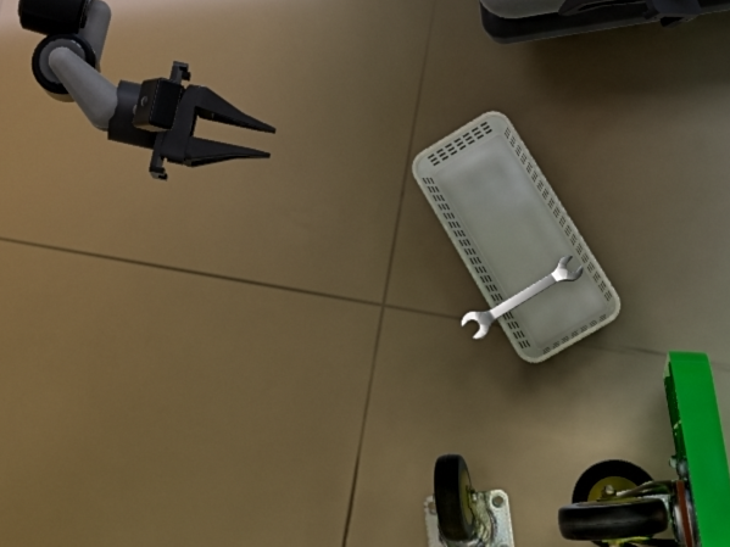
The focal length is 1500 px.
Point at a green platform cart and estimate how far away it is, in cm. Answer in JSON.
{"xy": [680, 394], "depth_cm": 121.5}
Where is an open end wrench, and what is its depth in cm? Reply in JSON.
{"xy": [561, 268], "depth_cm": 172.2}
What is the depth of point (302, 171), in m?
1.86
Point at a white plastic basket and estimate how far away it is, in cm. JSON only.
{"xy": [531, 243], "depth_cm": 175.6}
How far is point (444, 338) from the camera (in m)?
1.76
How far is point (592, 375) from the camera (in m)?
1.70
